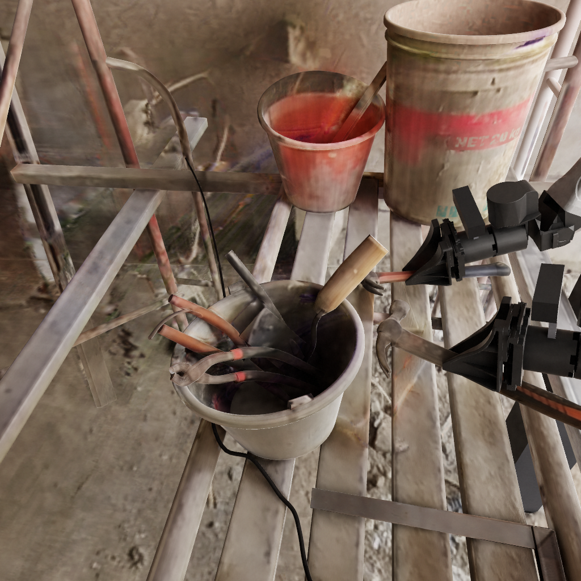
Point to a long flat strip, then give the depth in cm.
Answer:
(389,513), 57.5 cm

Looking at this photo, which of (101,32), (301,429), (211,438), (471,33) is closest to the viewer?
(301,429)

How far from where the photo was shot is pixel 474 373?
2.019ft

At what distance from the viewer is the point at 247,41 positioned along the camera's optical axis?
5.450 ft

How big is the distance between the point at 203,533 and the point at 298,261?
40.06 inches

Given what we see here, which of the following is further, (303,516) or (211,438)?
(303,516)

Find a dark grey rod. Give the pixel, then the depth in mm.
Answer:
[238, 265], 652 mm

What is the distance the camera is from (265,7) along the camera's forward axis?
158.1 cm

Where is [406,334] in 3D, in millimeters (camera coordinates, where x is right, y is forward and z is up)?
(170, 668, -64)

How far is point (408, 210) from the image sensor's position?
103.4cm

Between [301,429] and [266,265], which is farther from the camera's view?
[266,265]

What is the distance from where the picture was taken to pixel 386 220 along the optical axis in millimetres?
2116

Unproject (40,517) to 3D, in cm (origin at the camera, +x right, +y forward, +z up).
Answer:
(-82.0, 149.4, -74.3)

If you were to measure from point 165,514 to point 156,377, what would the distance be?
0.569 meters

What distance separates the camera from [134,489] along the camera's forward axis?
1556mm

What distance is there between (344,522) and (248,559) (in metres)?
0.127

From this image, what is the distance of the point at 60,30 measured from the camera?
1702mm

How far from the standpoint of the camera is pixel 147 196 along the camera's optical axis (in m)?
1.303

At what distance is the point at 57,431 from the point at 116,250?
97.7cm
